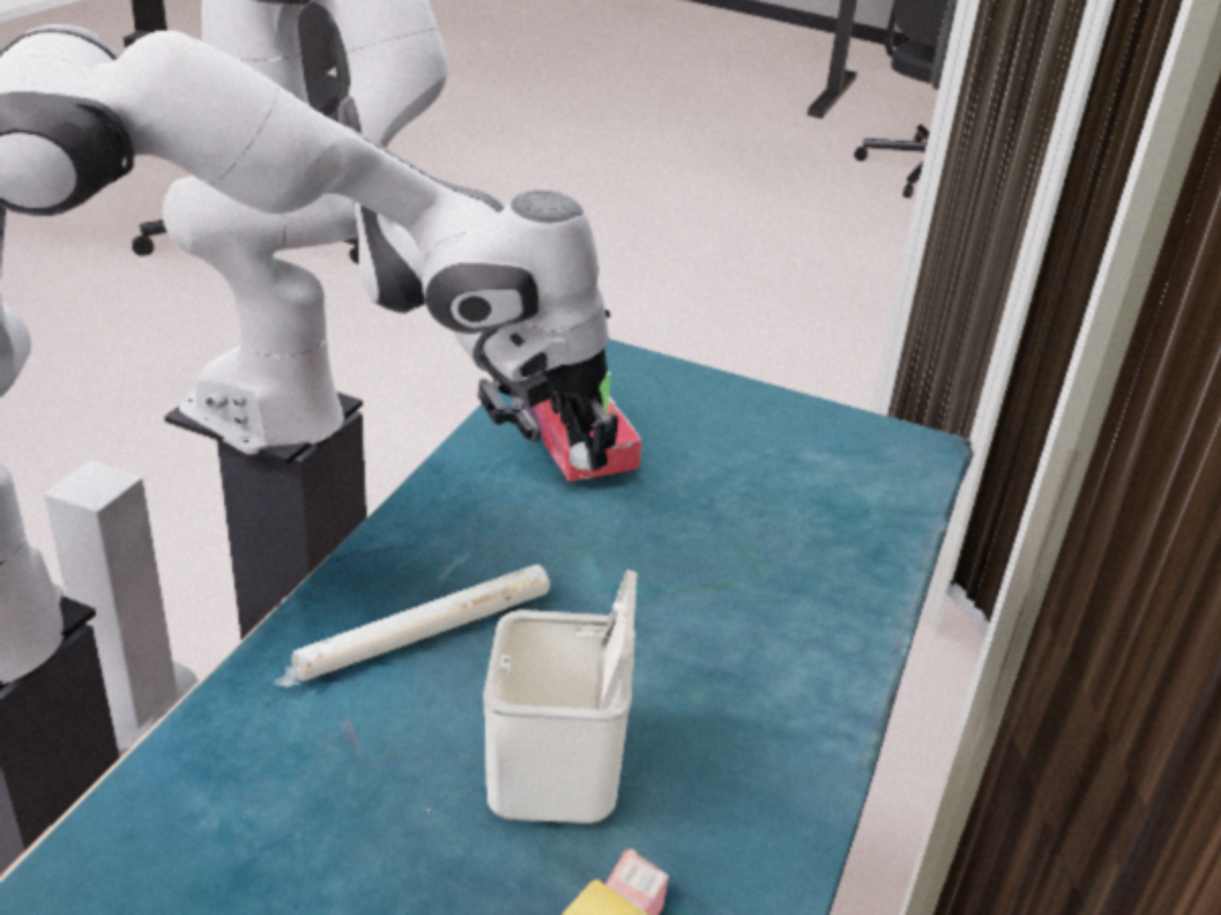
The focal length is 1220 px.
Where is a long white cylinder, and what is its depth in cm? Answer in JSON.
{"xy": [341, 655], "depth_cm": 135.6}
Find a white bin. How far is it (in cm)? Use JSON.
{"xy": [549, 675], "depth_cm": 131.1}
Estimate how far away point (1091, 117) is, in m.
2.02
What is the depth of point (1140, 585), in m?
1.25
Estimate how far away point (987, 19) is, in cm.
240.5
